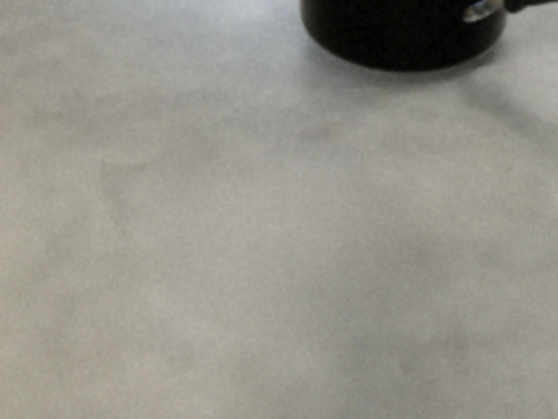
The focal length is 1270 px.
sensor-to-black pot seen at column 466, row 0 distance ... 883 mm.
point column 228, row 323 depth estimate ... 719 mm.
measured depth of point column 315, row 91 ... 907 mm.
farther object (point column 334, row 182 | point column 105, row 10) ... Point column 105, row 10.
